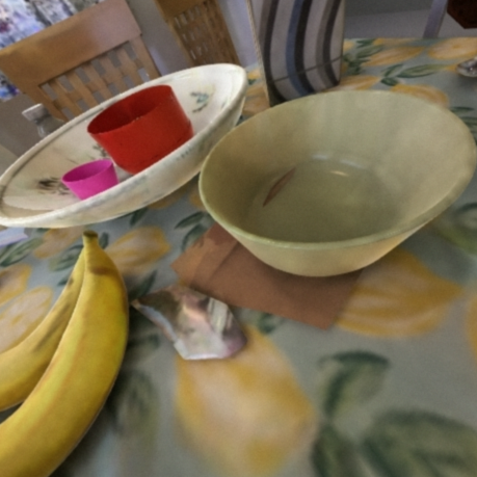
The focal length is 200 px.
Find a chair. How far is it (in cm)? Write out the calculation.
Pixel: (88, 29)
Edge pixels: (21, 92), (142, 34)
Size in the image = sqrt((142 - 21)^2 + (92 - 34)^2) = 134 px
Actual size ≈ 39.9 cm
Depth = focal length * actual size / size in the image = 200 * 39.9 / 134 = 59.6 cm
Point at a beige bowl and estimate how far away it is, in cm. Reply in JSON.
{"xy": [396, 185], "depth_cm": 14.0}
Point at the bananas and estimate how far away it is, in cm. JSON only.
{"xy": [56, 369], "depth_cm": 11.2}
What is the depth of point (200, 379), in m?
0.120
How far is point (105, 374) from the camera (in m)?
0.121
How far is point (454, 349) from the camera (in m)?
0.099
